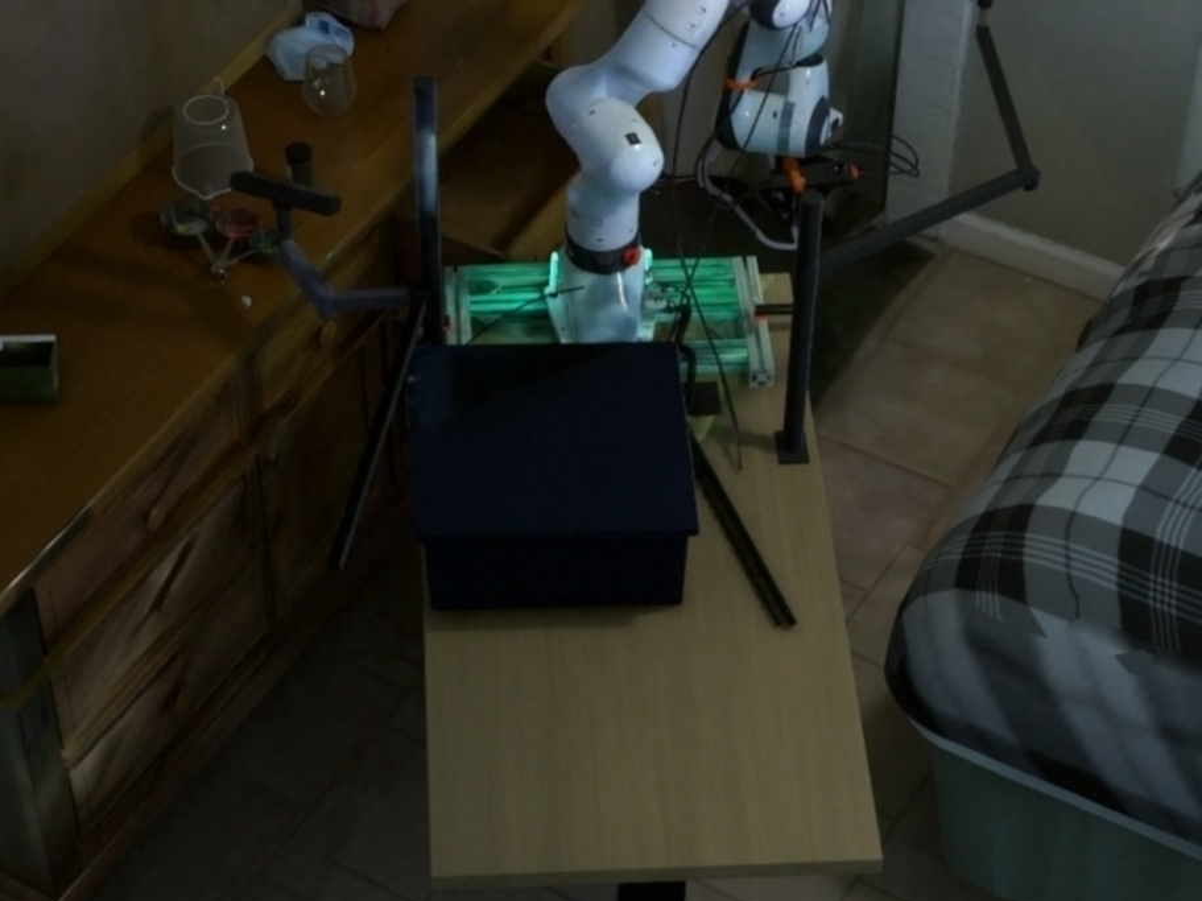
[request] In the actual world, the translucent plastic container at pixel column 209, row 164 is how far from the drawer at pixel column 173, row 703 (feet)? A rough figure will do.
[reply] 3 ft
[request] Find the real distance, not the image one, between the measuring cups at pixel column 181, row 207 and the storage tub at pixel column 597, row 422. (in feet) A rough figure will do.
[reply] 3 ft
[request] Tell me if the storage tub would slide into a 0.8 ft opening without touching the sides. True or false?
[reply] false
